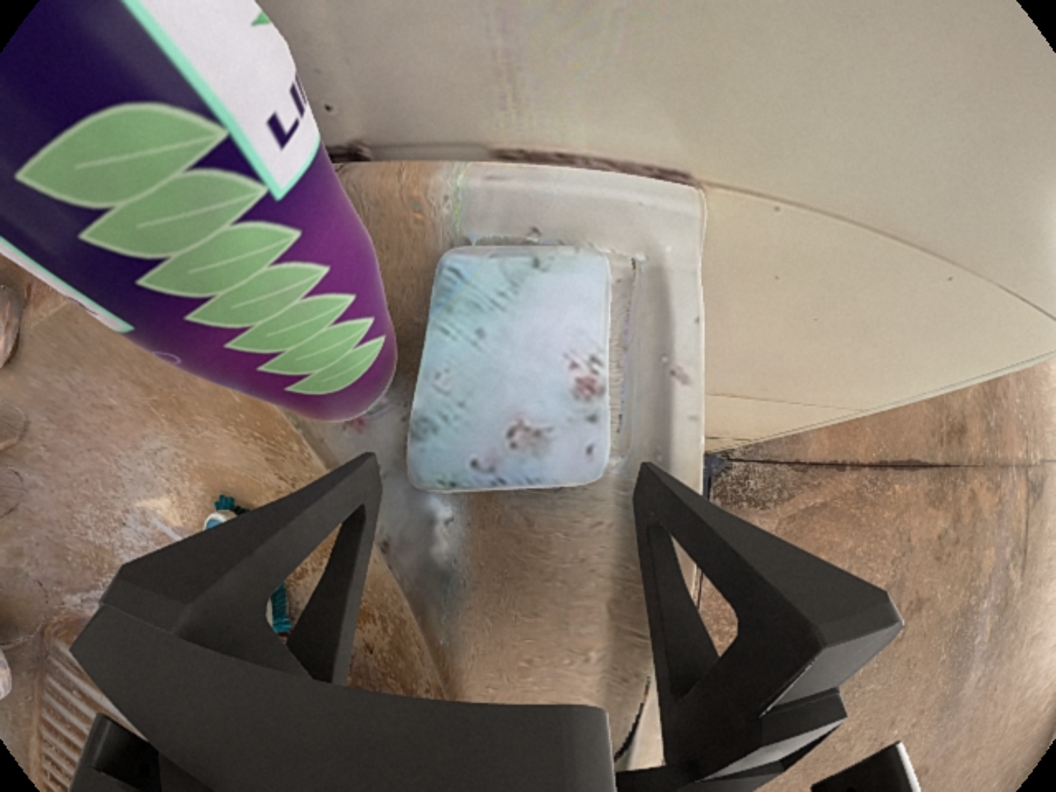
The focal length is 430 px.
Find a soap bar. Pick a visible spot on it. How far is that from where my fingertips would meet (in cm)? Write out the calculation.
Where the fingertips would meet: at (507, 477), depth ≈ 11.7 cm
Soap bar: at (512, 357), depth ≈ 12.3 cm
Ahead = object depth − fingertip depth = 12.3 − 11.7 = 0.6 cm
Right of the fingertips ≈ 0.1 cm
Down from the fingertips ≈ -3.3 cm
Total distance = √(ahead² + right² + down²) = √(0.6² + 0.1² + (-3.3)²) = 3.4 cm
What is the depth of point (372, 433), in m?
0.142
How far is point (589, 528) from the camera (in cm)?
13.5
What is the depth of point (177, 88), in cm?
2.9
